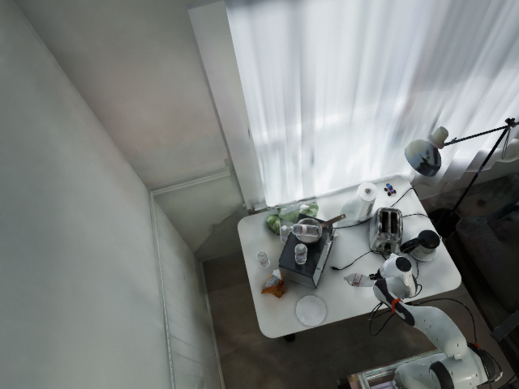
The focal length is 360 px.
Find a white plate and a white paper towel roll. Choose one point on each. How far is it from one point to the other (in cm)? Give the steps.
White plate: at (314, 315), depth ≈ 206.7 cm
White paper towel roll: at (354, 213), depth ≈ 225.6 cm
Gap across the image ≈ 63.9 cm
Depth gap = 225.6 - 206.7 = 18.9 cm
Straight-line distance = sqrt(gap across the image^2 + depth gap^2) = sqrt(63.9^2 + 18.9^2) = 66.6 cm
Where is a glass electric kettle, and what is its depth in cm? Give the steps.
Position in the image: (422, 249)
Opposite edges: (411, 239), (436, 252)
Size in pixels = sqrt((436 - 411)^2 + (252 - 239)^2) = 28 px
Real size ≈ 16.1 cm
Distance from the camera = focal length * real size / size in pixels = 360 * 16.1 / 28 = 207.0 cm
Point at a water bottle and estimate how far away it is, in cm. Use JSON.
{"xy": [359, 279], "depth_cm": 209.2}
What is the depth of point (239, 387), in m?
2.595
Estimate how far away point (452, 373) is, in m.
1.230
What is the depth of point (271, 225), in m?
2.354
